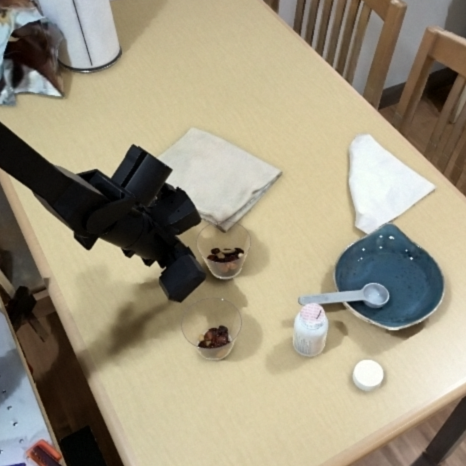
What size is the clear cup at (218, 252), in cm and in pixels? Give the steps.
Physical span ≈ 9.1 cm
Opposite edges: (211, 271), (231, 221)
Span in pixels = √((231 - 211)² + (271 - 221)²) = 54 px
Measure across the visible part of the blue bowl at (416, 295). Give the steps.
Physical span ≈ 18.1 cm
Opposite edges: (351, 244), (425, 318)
Span in pixels = √((425 - 351)² + (318 - 244)²) = 105 px
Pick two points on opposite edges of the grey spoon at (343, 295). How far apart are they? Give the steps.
Physical span ≈ 14.1 cm
Opposite edges: (304, 295), (388, 295)
Span in pixels = 388 - 304 = 84 px
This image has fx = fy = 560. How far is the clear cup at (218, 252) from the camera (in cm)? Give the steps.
Distance from the camera = focal length × physical span / span in pixels = 560 × 9.1 / 54 = 94.4 cm
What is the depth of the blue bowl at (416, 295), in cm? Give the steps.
Distance from the camera = focal length × physical span / span in pixels = 560 × 18.1 / 105 = 96.5 cm
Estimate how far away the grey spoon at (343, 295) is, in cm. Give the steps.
Distance from the camera = focal length × physical span / span in pixels = 560 × 14.1 / 84 = 94.0 cm
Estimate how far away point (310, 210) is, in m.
1.048
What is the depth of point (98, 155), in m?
1.108
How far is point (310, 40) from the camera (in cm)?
158.5
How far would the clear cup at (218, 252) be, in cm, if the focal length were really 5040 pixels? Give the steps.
Distance from the camera = focal length × physical span / span in pixels = 5040 × 9.1 / 54 = 849.3 cm
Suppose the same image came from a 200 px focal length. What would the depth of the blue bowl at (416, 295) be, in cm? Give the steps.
Distance from the camera = focal length × physical span / span in pixels = 200 × 18.1 / 105 = 34.5 cm
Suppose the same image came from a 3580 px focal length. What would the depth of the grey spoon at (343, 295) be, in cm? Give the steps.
Distance from the camera = focal length × physical span / span in pixels = 3580 × 14.1 / 84 = 600.9 cm
